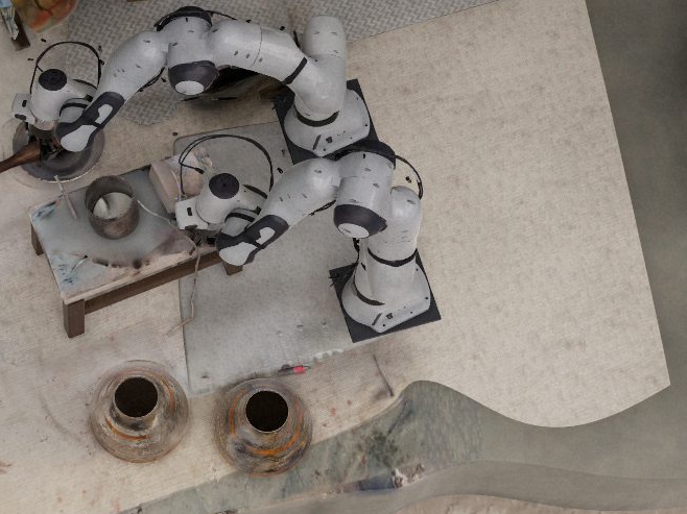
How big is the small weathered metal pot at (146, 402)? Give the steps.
Physical size ~ 25.4 cm
Edges: (89, 413), (189, 413)
Apparent size = 189 - 89 = 100 px
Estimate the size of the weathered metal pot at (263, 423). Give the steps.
Physical size ~ 25.4 cm
Edges: (212, 427), (312, 427)
Apparent size = 312 - 212 = 100 px
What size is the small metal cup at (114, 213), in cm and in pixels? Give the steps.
Physical size ~ 16.0 cm
Edges: (98, 178), (125, 237)
Apparent size = sqrt((125 - 98)**2 + (237 - 178)**2) = 65 px
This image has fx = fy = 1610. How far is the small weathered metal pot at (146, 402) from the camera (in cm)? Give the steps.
Depth = focal length * physical size / apparent size = 1610 * 25.4 / 100 = 408.9 cm
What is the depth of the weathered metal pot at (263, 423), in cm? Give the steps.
Depth = focal length * physical size / apparent size = 1610 * 25.4 / 100 = 408.9 cm
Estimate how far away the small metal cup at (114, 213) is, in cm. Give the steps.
Depth = focal length * physical size / apparent size = 1610 * 16.0 / 65 = 396.3 cm
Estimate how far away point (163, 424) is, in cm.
401.2
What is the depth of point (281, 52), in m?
3.80
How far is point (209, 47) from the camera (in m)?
3.78
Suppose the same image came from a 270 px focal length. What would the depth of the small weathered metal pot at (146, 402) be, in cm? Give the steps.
Depth = focal length * physical size / apparent size = 270 * 25.4 / 100 = 68.6 cm
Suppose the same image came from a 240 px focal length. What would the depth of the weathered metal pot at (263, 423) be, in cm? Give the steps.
Depth = focal length * physical size / apparent size = 240 * 25.4 / 100 = 61.0 cm
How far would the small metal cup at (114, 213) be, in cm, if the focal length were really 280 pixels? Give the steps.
Depth = focal length * physical size / apparent size = 280 * 16.0 / 65 = 68.9 cm
